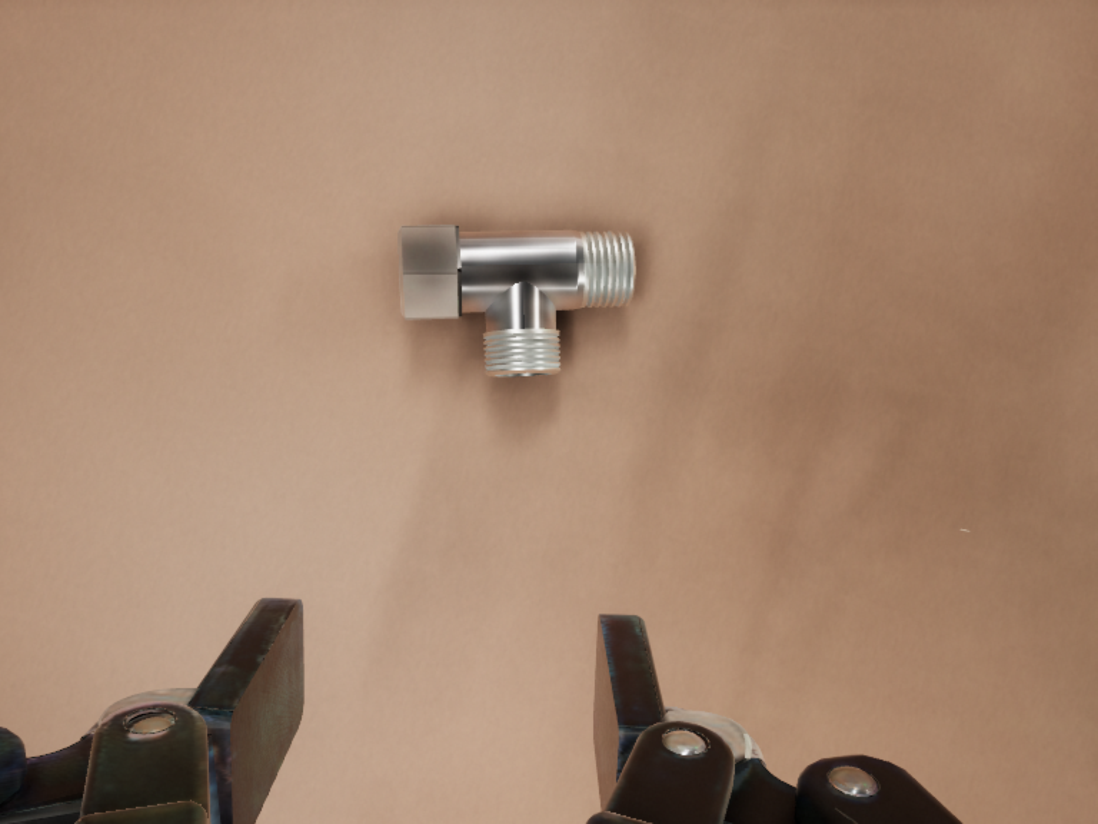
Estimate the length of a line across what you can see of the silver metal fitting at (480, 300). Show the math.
Real size ≈ 5.7 cm
Endpoints: (400, 298), (626, 306)
Size in pixels = √((626 − 400)² + (306 − 298)²) = 226 px
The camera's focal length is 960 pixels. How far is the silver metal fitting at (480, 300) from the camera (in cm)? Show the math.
Distance = focal length × real size / size in pixels = 960 × 5.7 / 226 = 24.2 cm
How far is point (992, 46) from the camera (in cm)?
26.6
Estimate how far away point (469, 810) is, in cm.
24.2
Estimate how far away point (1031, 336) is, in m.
0.26
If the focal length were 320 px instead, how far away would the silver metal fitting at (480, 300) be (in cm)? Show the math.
Distance = focal length × real size / size in pixels = 320 × 5.7 / 226 = 8.1 cm
